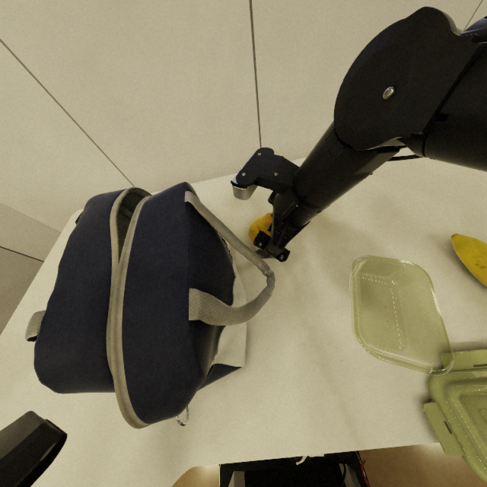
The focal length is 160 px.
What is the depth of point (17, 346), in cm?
32.6
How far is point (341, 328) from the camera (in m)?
0.253
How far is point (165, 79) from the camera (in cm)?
32.1
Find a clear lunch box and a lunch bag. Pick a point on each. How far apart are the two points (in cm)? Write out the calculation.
Clear lunch box: pixel (402, 308), depth ≈ 24.7 cm
Lunch bag: pixel (135, 255), depth ≈ 13.3 cm
Offset across the image ≈ 34.8 cm
Depth offset = 24.7 − 13.3 = 11.4 cm
Total distance = √(offset across the image² + depth offset²) = √(34.8² + 11.4²) = 36.6 cm
